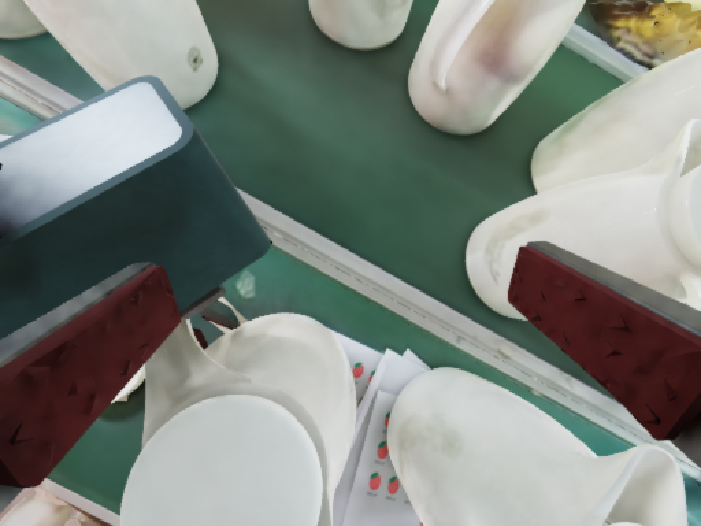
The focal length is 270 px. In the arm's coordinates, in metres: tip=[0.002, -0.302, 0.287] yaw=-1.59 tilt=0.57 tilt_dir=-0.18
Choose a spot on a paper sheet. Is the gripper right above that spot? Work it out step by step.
Paper sheet: pixel (394, 371)
Going straight down, the gripper lands at: (322, 300)
Gap right in the picture ≈ 0.083 m
Gap up in the picture ≈ -0.091 m
Picture right, in the arm's axes = (cos(yaw), sin(yaw)) = (cos(-1.59), sin(-1.59)) = (-0.019, -1.000)
Picture up, in the arm's axes = (-sin(yaw), cos(yaw)) = (1.000, -0.019)
Move = gap right × picture right + gap up × picture up = 0.083 × (-0.019, -1.000) + (-0.091) × (1.000, -0.019) = (-0.093, -0.081) m
New position = tip + move = (0.002, -0.302) + (-0.093, -0.081) = (-0.091, -0.383) m
Distance to move = √((-0.093)² + (-0.081)²) = 0.123 m
Lined up (within 0.02 m)? 0.123 ≥ 0.02, so no
